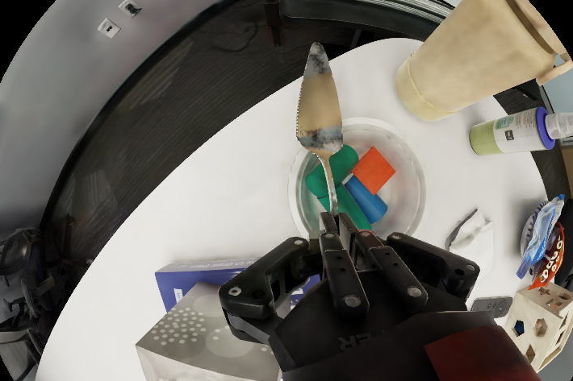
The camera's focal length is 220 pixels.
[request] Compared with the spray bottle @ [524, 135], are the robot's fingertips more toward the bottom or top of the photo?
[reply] The robot's fingertips are closer to the bottom edge than the spray bottle @ [524, 135].
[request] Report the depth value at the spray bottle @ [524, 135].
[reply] It's 5.5 inches away.
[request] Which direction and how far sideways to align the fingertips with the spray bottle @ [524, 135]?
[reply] For the spray bottle @ [524, 135]: 9.2 inches to the right.
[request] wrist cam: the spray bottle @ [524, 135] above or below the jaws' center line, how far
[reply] You need 4.1 inches up.
